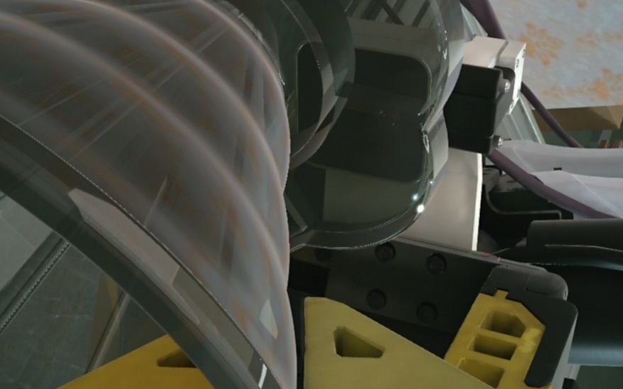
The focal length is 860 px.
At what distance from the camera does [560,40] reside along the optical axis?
2.966 ft

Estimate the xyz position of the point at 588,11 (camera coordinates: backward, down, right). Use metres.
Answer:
(-0.859, -0.184, 0.278)

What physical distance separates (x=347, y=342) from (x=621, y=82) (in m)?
0.88

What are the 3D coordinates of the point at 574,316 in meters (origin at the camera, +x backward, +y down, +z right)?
(-0.222, 0.031, 0.068)

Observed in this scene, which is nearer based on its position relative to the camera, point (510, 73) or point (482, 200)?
point (510, 73)

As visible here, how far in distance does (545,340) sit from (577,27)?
733 mm

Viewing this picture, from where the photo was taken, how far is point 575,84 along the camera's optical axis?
0.94 m

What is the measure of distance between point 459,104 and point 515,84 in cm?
3.2

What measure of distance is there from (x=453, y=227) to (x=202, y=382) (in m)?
0.19

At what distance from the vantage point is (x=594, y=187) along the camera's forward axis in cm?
39.9

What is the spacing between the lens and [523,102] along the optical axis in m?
0.98

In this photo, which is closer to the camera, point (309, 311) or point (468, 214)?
point (309, 311)

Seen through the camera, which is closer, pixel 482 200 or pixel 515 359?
pixel 515 359

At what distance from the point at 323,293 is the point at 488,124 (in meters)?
0.08

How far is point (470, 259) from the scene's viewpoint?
0.25 metres

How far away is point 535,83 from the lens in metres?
0.97

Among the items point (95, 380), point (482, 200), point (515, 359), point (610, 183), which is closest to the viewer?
point (95, 380)

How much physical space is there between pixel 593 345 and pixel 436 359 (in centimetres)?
24.2

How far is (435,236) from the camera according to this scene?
27.8 cm

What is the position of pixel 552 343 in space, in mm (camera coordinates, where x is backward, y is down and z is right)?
(-211, 37, 59)

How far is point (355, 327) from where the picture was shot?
0.332 ft

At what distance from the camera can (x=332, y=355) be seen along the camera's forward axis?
0.315ft

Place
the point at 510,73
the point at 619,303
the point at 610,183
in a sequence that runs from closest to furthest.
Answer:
1. the point at 510,73
2. the point at 619,303
3. the point at 610,183
